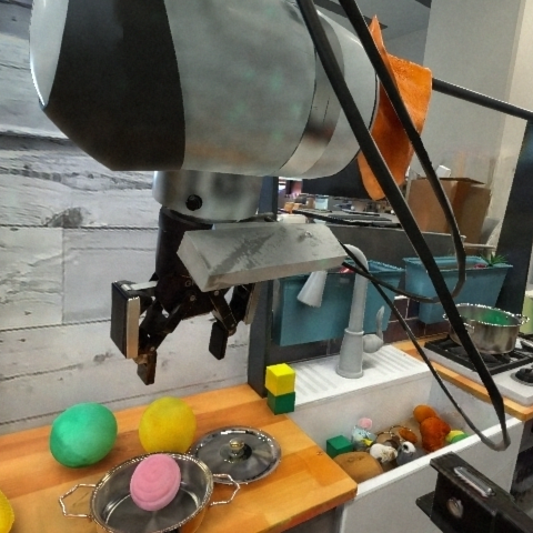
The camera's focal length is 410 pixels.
the grey faucet spout located at x=358, y=322 z-depth (centimeters): 65.6
the pink round toy located at x=159, y=492 width (real) (centimeters): 4.1
3D distance between the green ball shaped toy located at x=97, y=429 and the grey faucet spout located at x=358, y=322 (centimeters): 39.3
